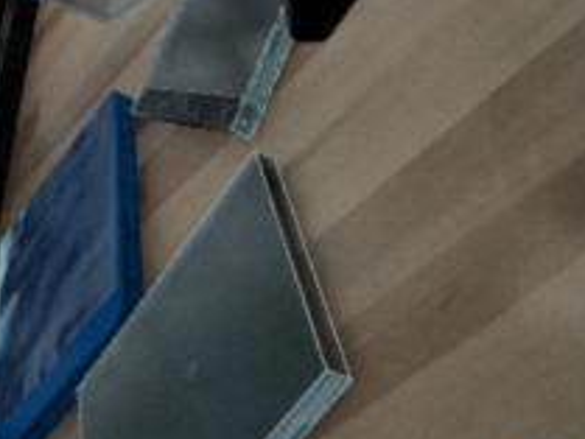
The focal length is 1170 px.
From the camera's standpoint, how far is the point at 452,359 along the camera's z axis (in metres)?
0.334

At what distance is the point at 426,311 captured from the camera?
0.351 meters

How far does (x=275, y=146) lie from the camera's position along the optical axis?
471 mm

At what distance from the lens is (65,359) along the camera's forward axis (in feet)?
1.757

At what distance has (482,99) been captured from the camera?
14.47 inches

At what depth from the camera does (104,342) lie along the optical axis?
51.1 centimetres

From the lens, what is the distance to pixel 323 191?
1.400 ft

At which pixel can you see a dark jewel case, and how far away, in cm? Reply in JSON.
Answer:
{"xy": [180, 362], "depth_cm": 44.6}

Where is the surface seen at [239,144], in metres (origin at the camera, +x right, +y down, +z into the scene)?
(-0.023, -0.032, 0.500)

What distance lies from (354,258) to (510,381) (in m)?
0.094

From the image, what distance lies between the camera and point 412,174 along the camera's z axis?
38.4 centimetres

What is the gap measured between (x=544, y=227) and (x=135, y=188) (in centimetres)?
28.8

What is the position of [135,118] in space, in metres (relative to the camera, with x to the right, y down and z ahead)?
(-0.083, -0.054, 0.616)

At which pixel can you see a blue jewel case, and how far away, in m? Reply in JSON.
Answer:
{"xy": [90, 292], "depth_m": 0.539}
